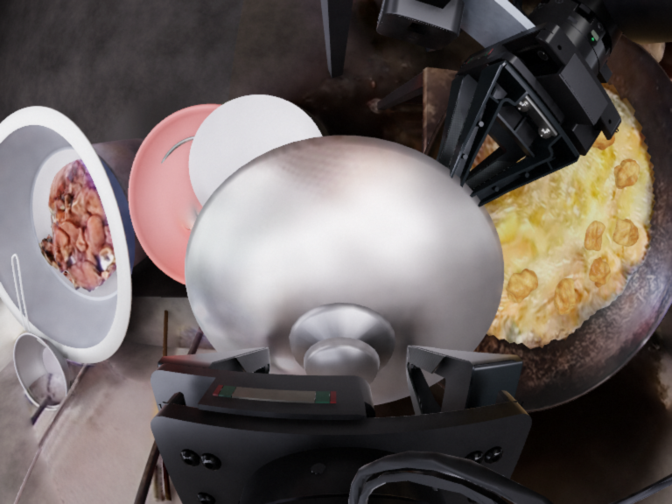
Give the range difference of the raw meat located at (89, 274) relative to the surface at (547, 403). I need it in cm. Round it.
26 cm
Where along the depth axis is the light grey container located at (27, 356), counting from the camera? I need it in cm. Round it.
63 cm
Depth to the dark rod located at (146, 472), please. I need it in cm. Round it.
43 cm
